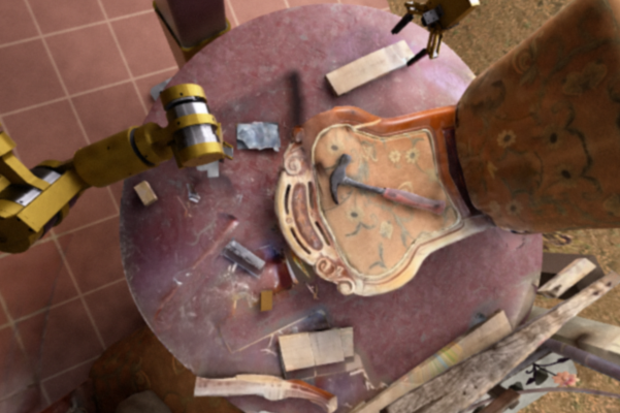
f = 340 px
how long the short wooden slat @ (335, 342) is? 20.3 cm
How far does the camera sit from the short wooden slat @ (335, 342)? 94.8 cm
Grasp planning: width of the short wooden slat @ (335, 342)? 9.8 cm
